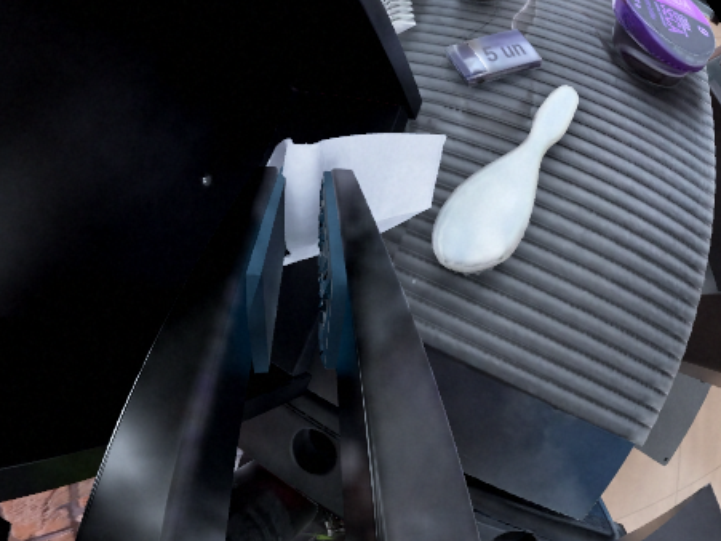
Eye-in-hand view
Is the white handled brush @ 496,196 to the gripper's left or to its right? right
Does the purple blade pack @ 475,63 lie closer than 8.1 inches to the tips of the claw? yes
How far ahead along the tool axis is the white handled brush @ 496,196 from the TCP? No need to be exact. 5 centimeters
